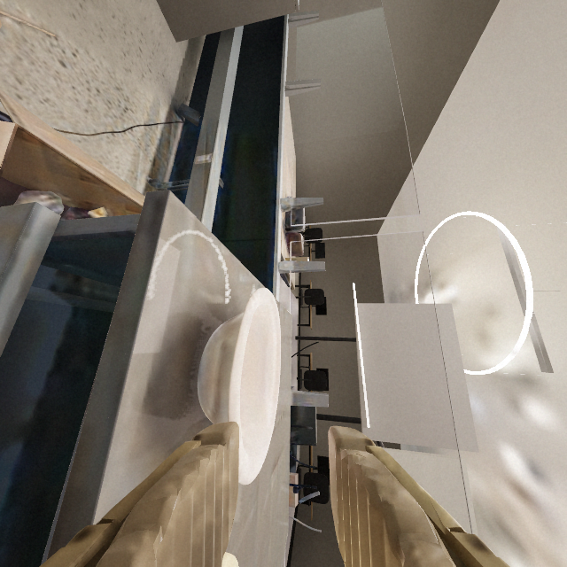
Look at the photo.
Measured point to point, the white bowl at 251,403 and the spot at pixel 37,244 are 230 mm apart.
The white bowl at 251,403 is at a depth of 209 mm.
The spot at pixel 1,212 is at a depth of 158 mm.
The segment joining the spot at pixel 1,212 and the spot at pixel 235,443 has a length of 252 mm.
